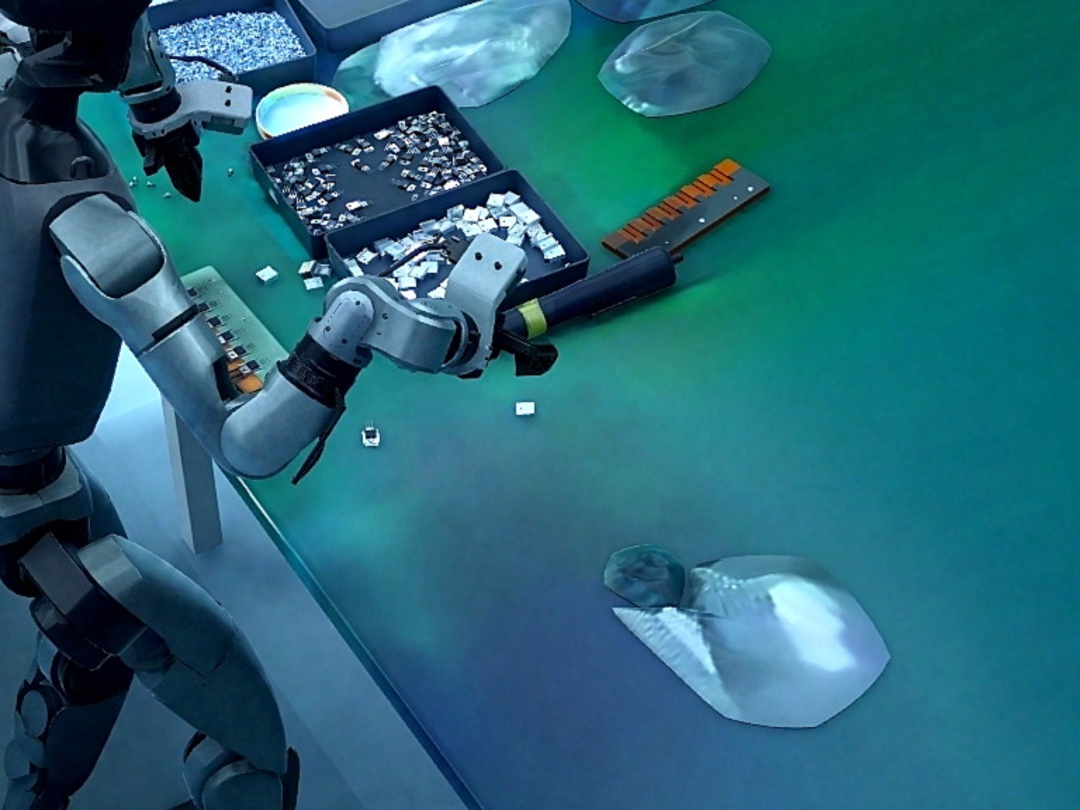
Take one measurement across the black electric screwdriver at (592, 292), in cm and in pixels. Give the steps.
Real size ≈ 4.0 cm
Opposite edges: (586, 277), (602, 314)
Apparent size = sqrt((602 - 586)^2 + (314 - 277)^2) = 40 px
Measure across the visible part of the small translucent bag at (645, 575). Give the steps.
Real size ≈ 7.1 cm
Opposite edges: (604, 575), (684, 575)
Apparent size = 684 - 604 = 80 px
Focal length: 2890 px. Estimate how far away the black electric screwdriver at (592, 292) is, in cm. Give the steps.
Distance from the camera = focal length * real size / apparent size = 2890 * 4.0 / 40 = 289.0 cm
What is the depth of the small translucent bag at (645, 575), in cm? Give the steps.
Distance from the camera = focal length * real size / apparent size = 2890 * 7.1 / 80 = 256.5 cm
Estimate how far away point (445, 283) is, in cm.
285.7
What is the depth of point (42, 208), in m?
2.41
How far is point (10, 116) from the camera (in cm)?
244.0
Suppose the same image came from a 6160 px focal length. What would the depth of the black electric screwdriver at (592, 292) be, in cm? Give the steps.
Distance from the camera = focal length * real size / apparent size = 6160 * 4.0 / 40 = 616.0 cm
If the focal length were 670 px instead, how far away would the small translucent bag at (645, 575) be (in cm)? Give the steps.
Distance from the camera = focal length * real size / apparent size = 670 * 7.1 / 80 = 59.5 cm
